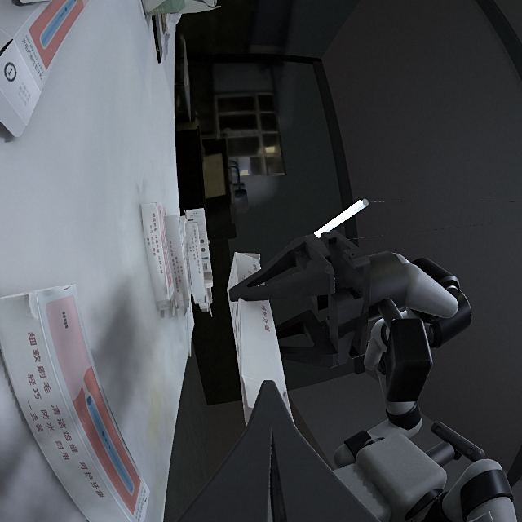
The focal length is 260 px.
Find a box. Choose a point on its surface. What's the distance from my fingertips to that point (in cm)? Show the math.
Where the fingertips would meet: pixel (268, 388), depth: about 10.3 cm
Box: pixel (192, 249), depth: about 59.3 cm
Ahead = object depth - fingertip depth = 59.3 - 10.3 = 49.0 cm
Right of the fingertips: about -16.1 cm
Down from the fingertips: about -7.9 cm
Distance = sqrt(ahead^2 + right^2 + down^2) = sqrt(49.0^2 + (-16.1)^2 + (-7.9)^2) = 52.2 cm
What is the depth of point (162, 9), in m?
0.34
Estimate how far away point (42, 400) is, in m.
0.08
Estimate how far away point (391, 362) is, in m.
0.14
